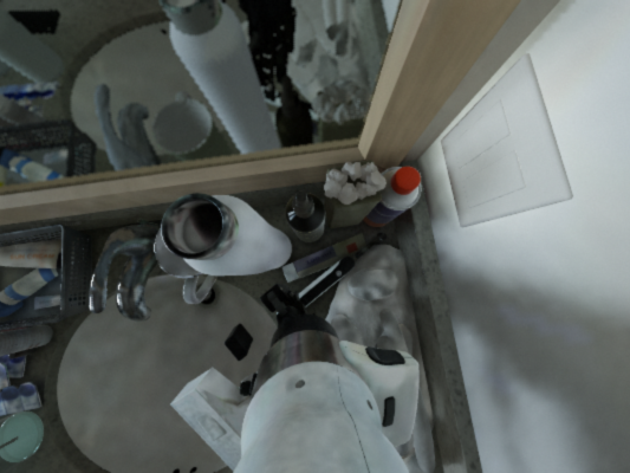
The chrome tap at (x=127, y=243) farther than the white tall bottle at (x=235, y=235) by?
14.6cm
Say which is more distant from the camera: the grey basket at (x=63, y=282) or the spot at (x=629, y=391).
the grey basket at (x=63, y=282)
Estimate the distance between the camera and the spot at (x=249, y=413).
13.0cm
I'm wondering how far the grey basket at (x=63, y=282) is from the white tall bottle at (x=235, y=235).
38.8cm
